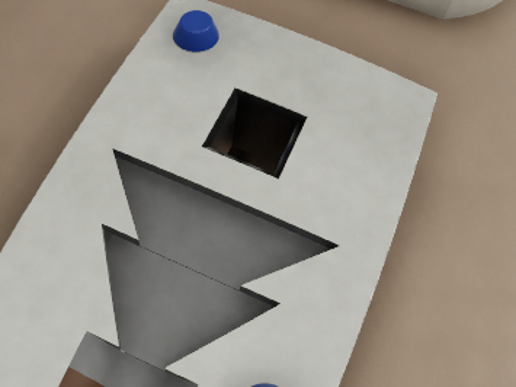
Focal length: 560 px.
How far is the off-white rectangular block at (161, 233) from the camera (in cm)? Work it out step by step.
Physical span ~ 6.6 cm
Opposite edges: (43, 181), (362, 322)
Span in pixels = sqrt((362 - 43)**2 + (322 - 181)**2) = 349 px
Distance = focal length * physical span / span in pixels = 560 * 6.6 / 349 = 10.6 cm
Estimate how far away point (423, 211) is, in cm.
13.2
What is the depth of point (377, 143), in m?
0.111
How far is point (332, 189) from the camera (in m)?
0.106
